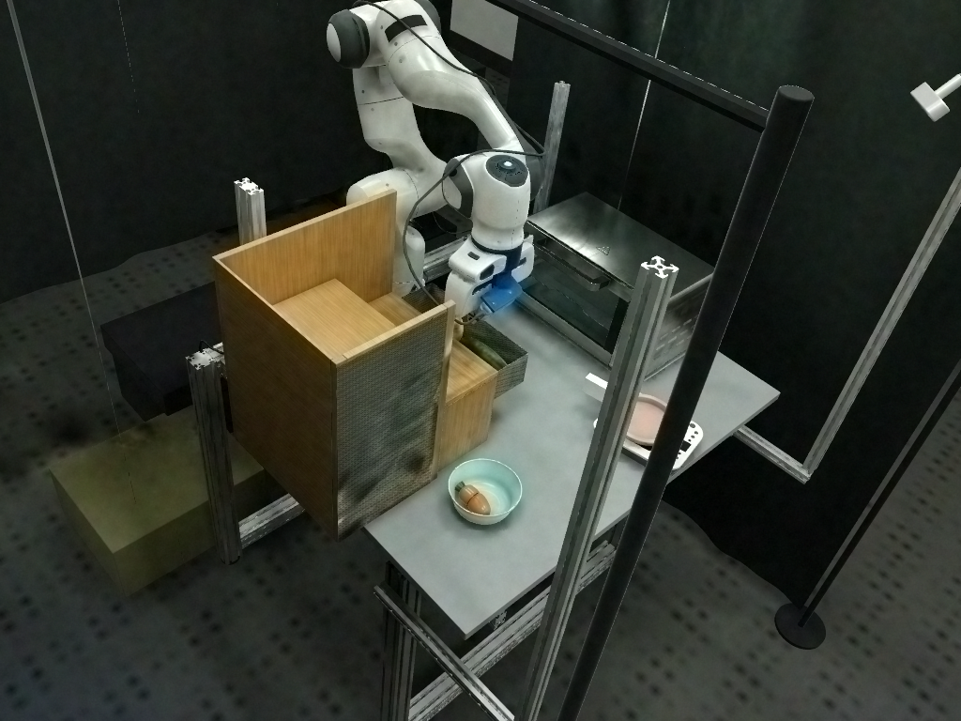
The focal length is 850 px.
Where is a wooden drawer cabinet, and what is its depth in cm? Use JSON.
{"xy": [309, 355], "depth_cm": 119.7}
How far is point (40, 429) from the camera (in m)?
2.643
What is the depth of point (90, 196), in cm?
208.7
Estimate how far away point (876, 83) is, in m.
1.671
